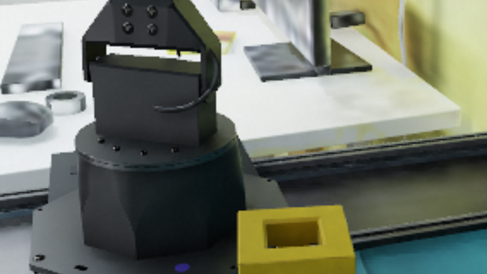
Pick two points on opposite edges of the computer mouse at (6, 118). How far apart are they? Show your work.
Real span ≈ 4.7 cm
Edge pixels: (6, 101), (6, 138)
Span in pixels = 138 − 101 = 37 px
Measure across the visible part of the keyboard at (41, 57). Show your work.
Real span ≈ 8.4 cm
Edge pixels: (10, 57), (63, 57)
Span in pixels = 63 − 10 = 53 px
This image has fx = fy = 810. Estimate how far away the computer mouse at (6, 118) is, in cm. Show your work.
Depth = focal length × real span / span in pixels = 810 × 4.7 / 37 = 102.9 cm
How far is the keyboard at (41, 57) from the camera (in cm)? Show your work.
Depth = focal length × real span / span in pixels = 810 × 8.4 / 53 = 128.4 cm
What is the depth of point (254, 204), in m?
0.686
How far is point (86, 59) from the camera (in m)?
0.613
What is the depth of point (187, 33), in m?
0.582
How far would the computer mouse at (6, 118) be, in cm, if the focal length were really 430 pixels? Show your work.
Depth = focal length × real span / span in pixels = 430 × 4.7 / 37 = 54.6 cm
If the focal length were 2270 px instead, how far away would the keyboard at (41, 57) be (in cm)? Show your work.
Depth = focal length × real span / span in pixels = 2270 × 8.4 / 53 = 359.8 cm
